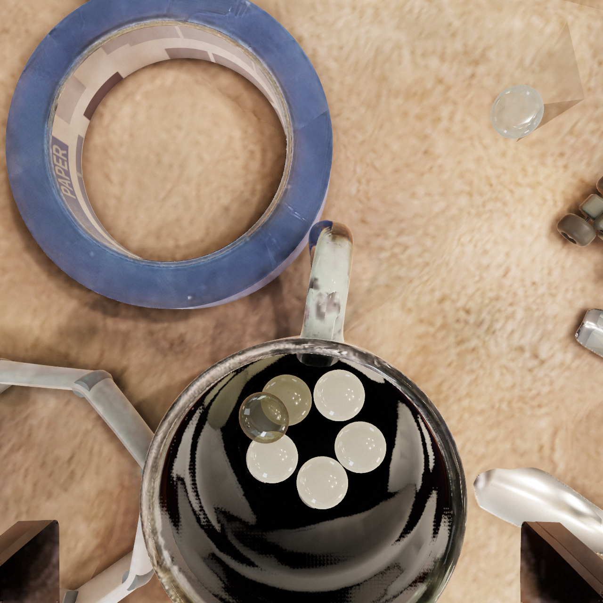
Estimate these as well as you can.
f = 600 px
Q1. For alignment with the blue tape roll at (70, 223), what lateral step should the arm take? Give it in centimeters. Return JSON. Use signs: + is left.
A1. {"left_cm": 7.2}

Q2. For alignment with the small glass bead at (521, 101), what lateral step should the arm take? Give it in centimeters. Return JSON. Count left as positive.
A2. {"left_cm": -8.0}

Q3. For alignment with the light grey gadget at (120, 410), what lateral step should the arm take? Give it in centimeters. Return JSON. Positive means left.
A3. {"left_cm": 5.6}

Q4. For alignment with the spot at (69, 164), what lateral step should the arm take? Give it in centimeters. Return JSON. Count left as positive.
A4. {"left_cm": 7.8}

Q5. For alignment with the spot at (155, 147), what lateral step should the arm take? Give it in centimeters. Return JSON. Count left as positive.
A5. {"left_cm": 5.0}

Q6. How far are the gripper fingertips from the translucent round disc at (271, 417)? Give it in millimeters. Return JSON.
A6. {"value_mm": 76}

